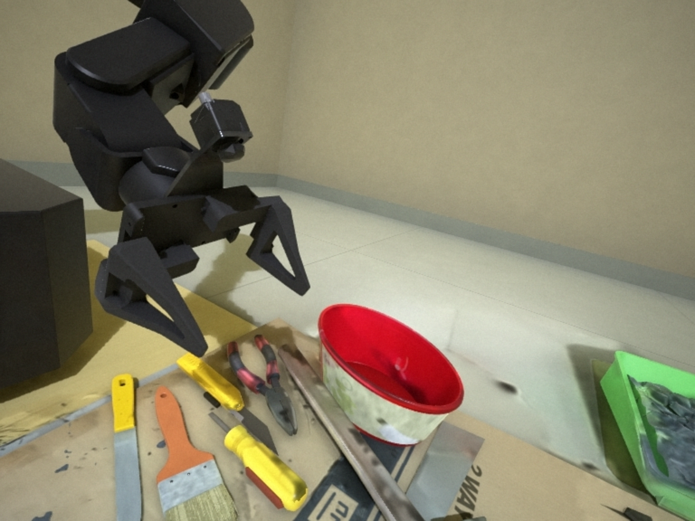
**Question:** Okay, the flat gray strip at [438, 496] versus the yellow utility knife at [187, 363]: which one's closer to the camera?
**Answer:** That's the flat gray strip.

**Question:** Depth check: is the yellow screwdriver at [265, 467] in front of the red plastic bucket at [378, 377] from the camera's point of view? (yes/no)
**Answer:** Yes

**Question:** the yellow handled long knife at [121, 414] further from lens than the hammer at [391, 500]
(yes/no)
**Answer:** Yes

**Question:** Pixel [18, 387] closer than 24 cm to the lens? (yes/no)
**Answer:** No

